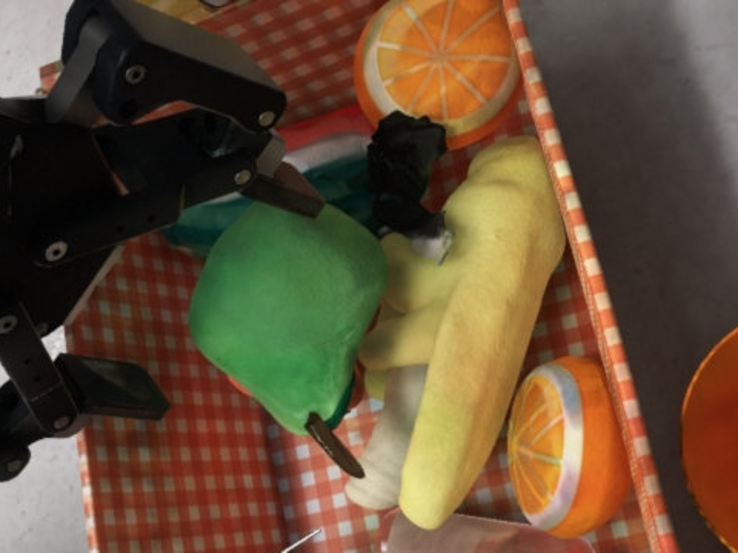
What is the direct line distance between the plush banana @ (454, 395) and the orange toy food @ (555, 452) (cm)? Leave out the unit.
3.7
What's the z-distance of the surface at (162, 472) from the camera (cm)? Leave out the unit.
43.1
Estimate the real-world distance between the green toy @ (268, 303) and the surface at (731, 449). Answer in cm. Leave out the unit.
15.5
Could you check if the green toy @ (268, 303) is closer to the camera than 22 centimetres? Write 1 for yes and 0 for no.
0
